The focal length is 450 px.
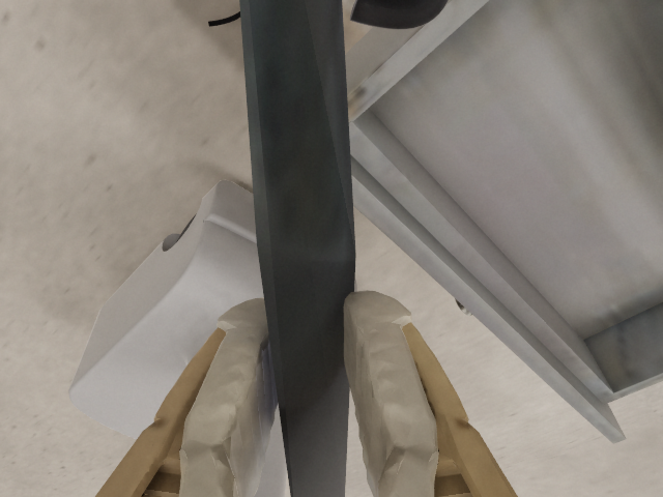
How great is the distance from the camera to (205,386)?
0.090 m

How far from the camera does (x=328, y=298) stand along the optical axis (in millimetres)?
102

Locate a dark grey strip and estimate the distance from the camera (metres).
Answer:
[309,156], 0.074 metres

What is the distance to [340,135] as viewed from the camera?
0.085 metres

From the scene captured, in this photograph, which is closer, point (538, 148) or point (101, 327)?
point (538, 148)

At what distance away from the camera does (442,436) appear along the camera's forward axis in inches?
3.18

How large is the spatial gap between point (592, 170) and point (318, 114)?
493 mm

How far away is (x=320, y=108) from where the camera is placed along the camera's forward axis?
7.3cm

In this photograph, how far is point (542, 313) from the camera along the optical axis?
50.9 cm

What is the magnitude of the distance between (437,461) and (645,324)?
2.161 ft

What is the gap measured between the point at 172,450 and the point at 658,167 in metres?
0.554

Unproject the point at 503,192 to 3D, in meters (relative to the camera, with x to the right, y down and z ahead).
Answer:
(0.187, -0.061, 0.492)

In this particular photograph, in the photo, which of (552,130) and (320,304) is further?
(552,130)

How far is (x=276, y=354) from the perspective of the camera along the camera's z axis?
0.090 meters

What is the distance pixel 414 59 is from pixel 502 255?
293 millimetres

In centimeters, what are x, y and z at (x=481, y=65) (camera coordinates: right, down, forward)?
(13.5, -16.5, 41.0)

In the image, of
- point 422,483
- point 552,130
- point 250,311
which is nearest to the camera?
point 422,483

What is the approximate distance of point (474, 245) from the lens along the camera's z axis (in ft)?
1.429
